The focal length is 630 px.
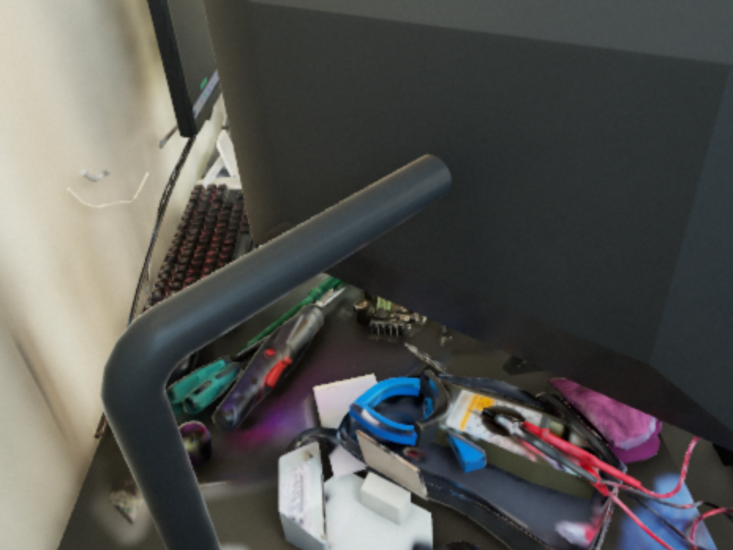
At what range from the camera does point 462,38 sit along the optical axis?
0.379 meters

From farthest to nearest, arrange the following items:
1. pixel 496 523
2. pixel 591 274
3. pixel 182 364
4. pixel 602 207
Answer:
pixel 182 364, pixel 496 523, pixel 591 274, pixel 602 207

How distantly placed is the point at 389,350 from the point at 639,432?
0.980ft

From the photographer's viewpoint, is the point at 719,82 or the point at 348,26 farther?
the point at 348,26

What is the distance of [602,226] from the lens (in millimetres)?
383

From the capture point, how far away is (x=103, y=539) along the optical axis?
601 millimetres

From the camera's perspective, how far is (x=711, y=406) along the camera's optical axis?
0.412 metres

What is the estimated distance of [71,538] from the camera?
604 mm

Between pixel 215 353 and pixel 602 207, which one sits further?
pixel 215 353

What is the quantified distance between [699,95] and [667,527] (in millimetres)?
435

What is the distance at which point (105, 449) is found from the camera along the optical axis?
68.8 cm

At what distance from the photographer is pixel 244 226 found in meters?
0.979

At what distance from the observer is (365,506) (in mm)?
600

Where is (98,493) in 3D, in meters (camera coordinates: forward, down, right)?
(0.642, 0.225, -0.276)

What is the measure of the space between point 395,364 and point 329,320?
121mm

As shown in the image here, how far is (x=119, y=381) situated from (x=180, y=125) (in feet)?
1.677

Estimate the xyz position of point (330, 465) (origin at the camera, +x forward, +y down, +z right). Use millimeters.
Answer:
(658, 199, -37)
